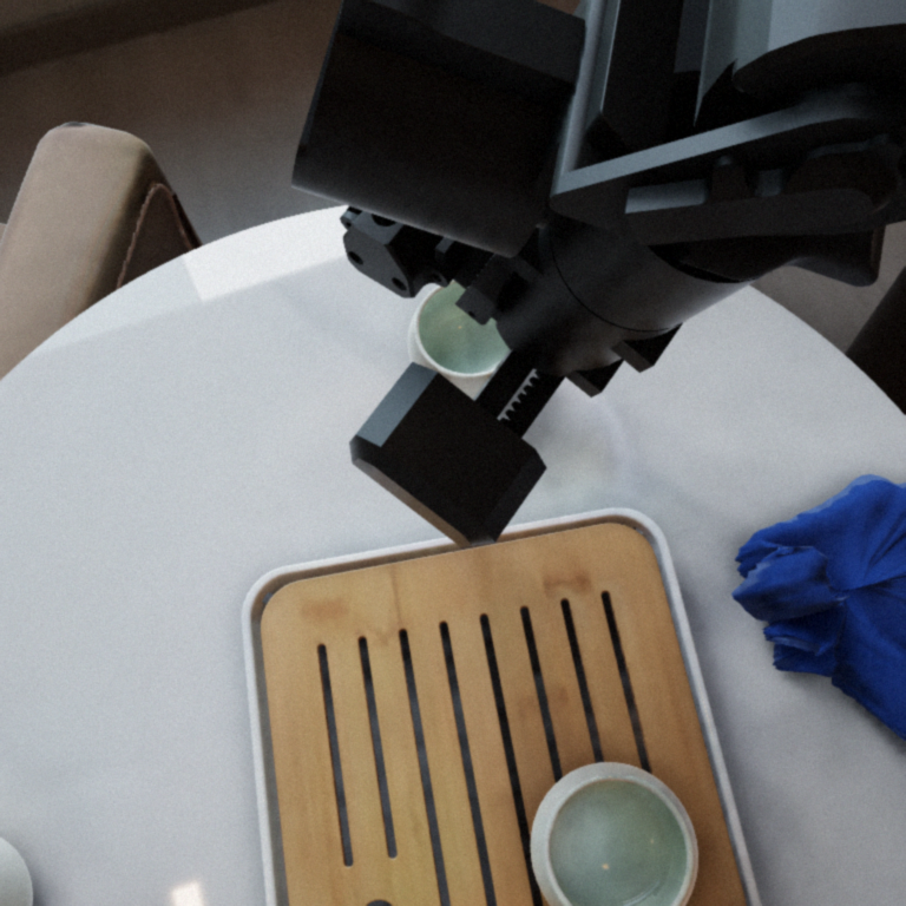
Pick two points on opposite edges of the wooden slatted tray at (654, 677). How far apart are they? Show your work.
Physical size ≈ 18.9 cm
Opposite edges: (273, 756), (695, 712)
Size in pixels = √((695 − 273)² + (756 − 712)²) = 424 px
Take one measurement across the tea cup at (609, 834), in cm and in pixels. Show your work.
Physical size ≈ 6.3 cm
Opposite edges: (530, 834), (694, 834)
Size in pixels = 694 − 530 = 164 px
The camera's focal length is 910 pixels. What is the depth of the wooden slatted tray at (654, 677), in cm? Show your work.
Depth = focal length × physical size / size in pixels = 910 × 18.9 / 424 = 40.6 cm
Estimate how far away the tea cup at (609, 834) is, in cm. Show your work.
Depth = focal length × physical size / size in pixels = 910 × 6.3 / 164 = 35.0 cm
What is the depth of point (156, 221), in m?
0.759
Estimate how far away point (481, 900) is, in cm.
38.2
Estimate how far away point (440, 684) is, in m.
0.413
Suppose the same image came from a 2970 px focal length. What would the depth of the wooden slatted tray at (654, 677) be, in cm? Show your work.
Depth = focal length × physical size / size in pixels = 2970 × 18.9 / 424 = 132.4 cm
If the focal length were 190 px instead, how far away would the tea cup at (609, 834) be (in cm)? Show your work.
Depth = focal length × physical size / size in pixels = 190 × 6.3 / 164 = 7.3 cm
